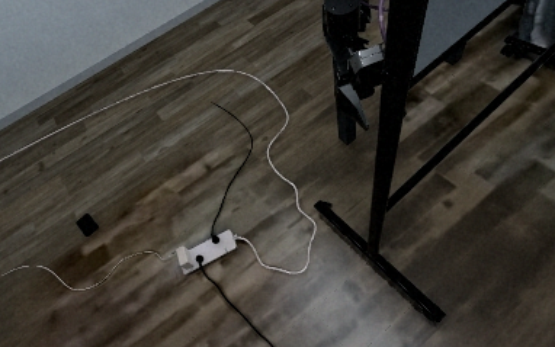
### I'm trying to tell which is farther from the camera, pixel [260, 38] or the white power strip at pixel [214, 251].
pixel [260, 38]

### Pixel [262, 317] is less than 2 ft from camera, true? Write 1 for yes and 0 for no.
0

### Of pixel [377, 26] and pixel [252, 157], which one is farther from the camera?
pixel [377, 26]

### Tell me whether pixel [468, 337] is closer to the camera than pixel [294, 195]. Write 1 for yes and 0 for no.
1

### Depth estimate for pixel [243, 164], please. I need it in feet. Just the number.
5.0

